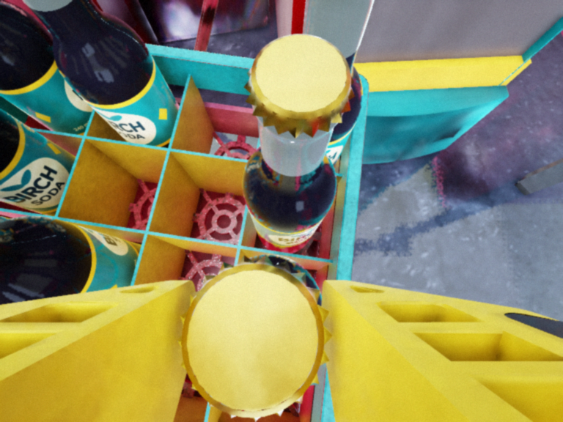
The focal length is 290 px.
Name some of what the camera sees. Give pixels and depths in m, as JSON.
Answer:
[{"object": "dark glass bottle", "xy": [281, 321], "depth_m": 0.055}]

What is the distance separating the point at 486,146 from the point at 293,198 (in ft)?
3.028

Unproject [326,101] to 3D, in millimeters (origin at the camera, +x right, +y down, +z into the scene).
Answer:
(12, -28, 75)

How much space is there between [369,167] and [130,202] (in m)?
0.667

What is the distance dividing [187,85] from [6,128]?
0.114 metres

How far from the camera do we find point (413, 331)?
0.114 ft

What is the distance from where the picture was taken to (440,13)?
0.442m

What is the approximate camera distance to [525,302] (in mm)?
730

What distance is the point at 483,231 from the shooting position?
2.540ft

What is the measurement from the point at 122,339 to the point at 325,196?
0.382 ft

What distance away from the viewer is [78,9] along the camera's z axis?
0.458 feet

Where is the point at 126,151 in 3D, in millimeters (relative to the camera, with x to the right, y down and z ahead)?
(-120, -46, 227)

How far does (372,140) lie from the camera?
2.198ft

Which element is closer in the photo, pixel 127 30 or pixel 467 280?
pixel 127 30

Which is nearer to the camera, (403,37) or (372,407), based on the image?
(372,407)

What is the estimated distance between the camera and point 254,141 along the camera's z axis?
2.729 feet

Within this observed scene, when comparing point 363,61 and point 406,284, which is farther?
point 406,284

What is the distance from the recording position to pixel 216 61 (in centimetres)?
21.5
